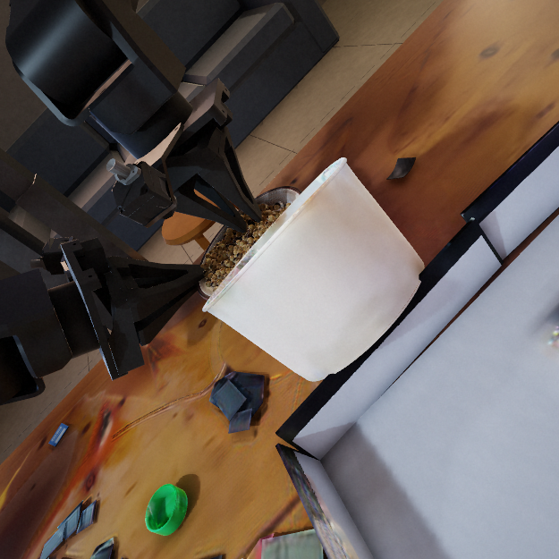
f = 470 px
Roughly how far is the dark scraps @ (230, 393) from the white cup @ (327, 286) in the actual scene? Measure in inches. 6.0 in
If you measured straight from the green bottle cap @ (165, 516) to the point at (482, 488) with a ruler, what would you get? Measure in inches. 8.3 in
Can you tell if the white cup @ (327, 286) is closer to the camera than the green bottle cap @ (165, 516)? Yes
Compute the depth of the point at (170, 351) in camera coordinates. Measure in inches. 17.5 in
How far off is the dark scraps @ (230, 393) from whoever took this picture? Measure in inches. 13.5 in
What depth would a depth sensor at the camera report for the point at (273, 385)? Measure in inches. 12.9 in
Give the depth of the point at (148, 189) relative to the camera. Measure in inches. 10.3 in
